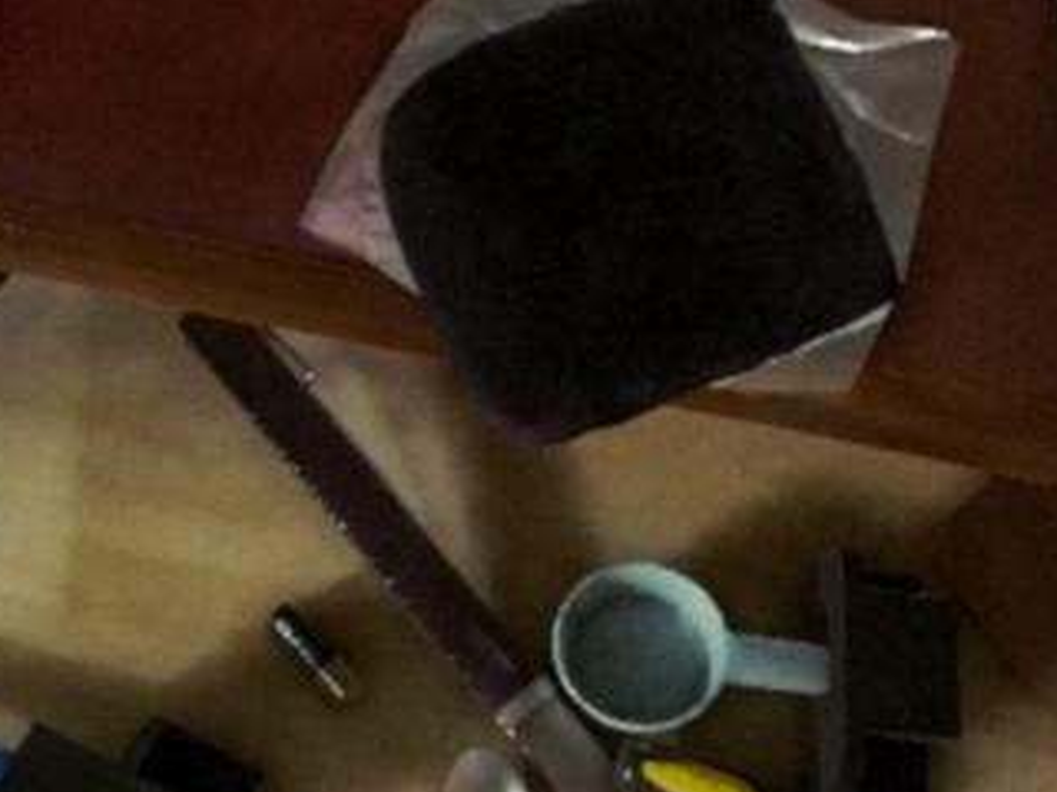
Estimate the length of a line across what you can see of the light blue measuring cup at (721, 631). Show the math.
Physical size ≈ 15.6 cm
Edge pixels: (587, 579), (960, 725)
Apparent size = √((960 - 587)² + (725 - 579)²) = 401 px
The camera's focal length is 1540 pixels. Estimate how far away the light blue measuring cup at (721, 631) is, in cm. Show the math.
Distance = focal length × physical size / apparent size = 1540 × 15.6 / 401 = 59.9 cm
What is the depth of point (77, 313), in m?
0.753
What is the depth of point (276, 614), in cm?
66.4
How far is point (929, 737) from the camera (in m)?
0.597
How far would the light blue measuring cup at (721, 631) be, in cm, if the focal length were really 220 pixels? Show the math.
Distance = focal length × physical size / apparent size = 220 × 15.6 / 401 = 8.6 cm
